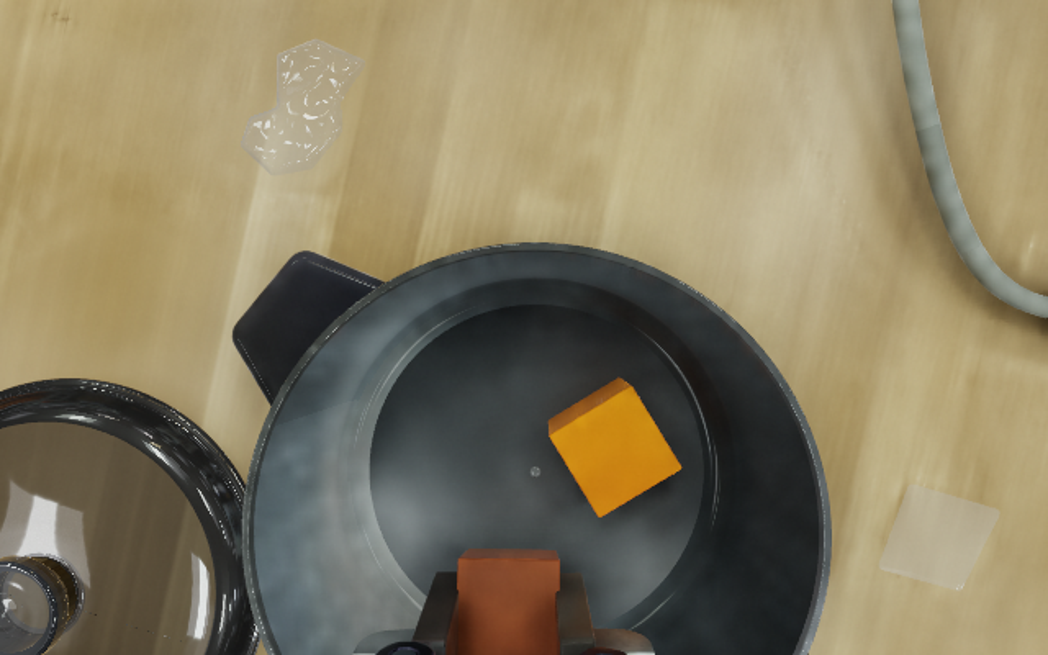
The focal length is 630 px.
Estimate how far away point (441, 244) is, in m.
0.194
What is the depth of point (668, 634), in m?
0.180
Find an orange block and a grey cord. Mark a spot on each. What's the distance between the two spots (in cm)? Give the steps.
Orange block: at (618, 421), depth ≈ 16.4 cm
Grey cord: at (1022, 302), depth ≈ 17.8 cm
Difference across the image ≈ 12.0 cm
Depth difference = 17.8 - 16.4 = 1.4 cm
Straight-line distance = √(difference across the image² + depth difference²) = √(12.0² + 1.4²) = 12.1 cm
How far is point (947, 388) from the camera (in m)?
0.190
